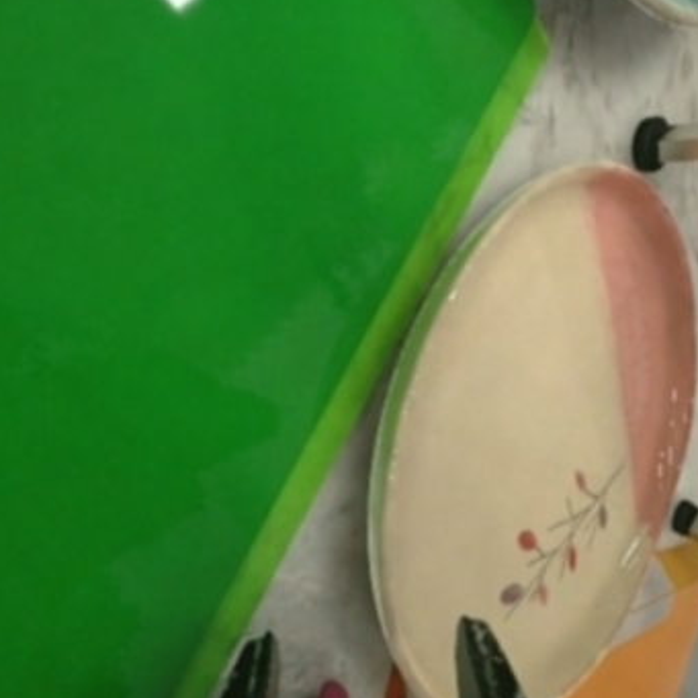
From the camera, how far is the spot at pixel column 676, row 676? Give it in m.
Approximately 0.357 metres
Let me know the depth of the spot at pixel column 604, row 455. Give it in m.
Approximately 0.211 metres
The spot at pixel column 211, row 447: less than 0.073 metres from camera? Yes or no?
No
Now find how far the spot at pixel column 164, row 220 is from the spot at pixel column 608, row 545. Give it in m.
Approximately 0.244 metres
